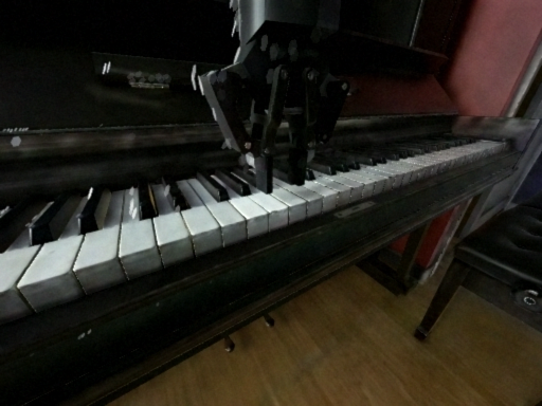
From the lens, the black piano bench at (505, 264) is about 535 mm away.
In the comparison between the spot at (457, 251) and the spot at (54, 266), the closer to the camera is the spot at (54, 266).
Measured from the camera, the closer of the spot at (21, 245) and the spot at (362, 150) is the spot at (21, 245).
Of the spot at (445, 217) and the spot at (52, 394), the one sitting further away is the spot at (445, 217).
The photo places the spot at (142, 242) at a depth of 150 mm.
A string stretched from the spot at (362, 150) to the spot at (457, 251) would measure 493 mm.
